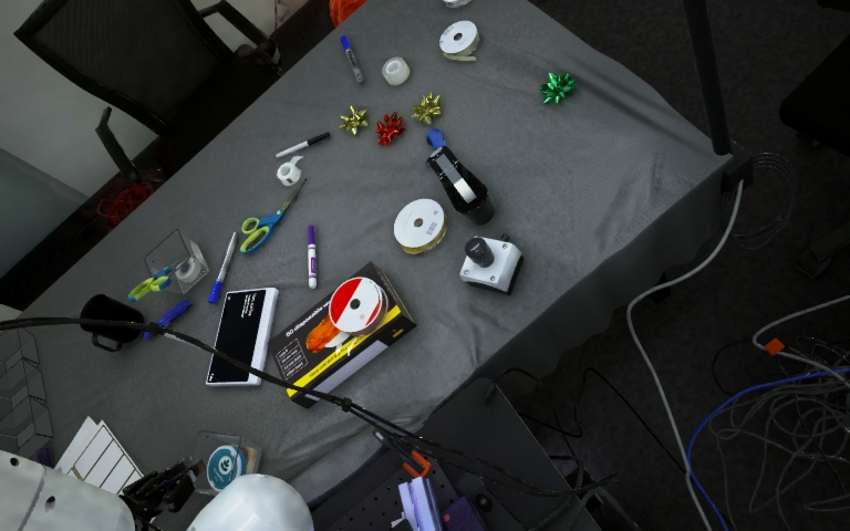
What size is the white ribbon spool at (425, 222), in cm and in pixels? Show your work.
Physical size: about 10.1 cm
Edge pixels: (397, 240), (443, 211)
Apparent size = sqrt((443 - 397)^2 + (240 - 211)^2) = 54 px
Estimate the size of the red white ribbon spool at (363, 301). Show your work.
Physical size: about 9.8 cm
Edge pixels: (337, 328), (379, 286)
Apparent size = sqrt((379 - 337)^2 + (328 - 286)^2) = 59 px
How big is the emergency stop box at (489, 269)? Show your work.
Physical size: about 8.5 cm
Edge pixels: (485, 289), (497, 240)
Apparent size = sqrt((497 - 485)^2 + (289 - 240)^2) = 50 px
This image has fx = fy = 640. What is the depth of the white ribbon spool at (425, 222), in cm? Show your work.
Depth = focal length * physical size / apparent size = 640 * 10.1 / 54 = 119.7 cm
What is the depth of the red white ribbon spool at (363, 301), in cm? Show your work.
Depth = focal length * physical size / apparent size = 640 * 9.8 / 59 = 106.3 cm
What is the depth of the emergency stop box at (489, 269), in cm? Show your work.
Depth = focal length * physical size / apparent size = 640 * 8.5 / 50 = 108.8 cm
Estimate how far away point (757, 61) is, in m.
1.82
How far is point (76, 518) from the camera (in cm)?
50.6
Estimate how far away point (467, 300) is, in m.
1.07
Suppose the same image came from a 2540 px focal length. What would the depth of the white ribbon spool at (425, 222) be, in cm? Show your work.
Depth = focal length * physical size / apparent size = 2540 * 10.1 / 54 = 475.1 cm
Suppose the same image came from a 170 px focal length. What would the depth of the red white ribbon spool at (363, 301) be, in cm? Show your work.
Depth = focal length * physical size / apparent size = 170 * 9.8 / 59 = 28.2 cm
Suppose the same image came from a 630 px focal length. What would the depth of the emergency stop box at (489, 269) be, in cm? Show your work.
Depth = focal length * physical size / apparent size = 630 * 8.5 / 50 = 107.1 cm
